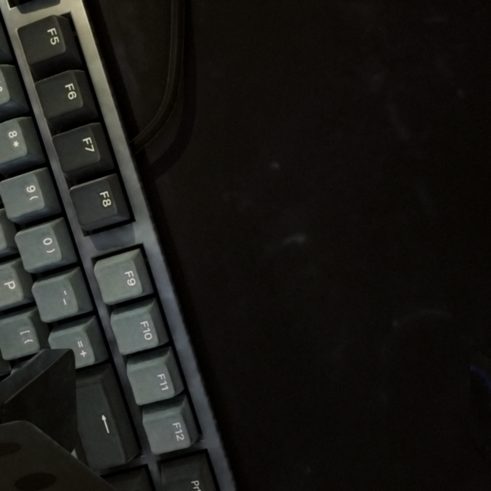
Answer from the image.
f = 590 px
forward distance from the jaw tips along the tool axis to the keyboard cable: 8.9 cm
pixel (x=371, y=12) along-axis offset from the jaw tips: 10.2 cm
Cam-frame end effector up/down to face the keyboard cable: up
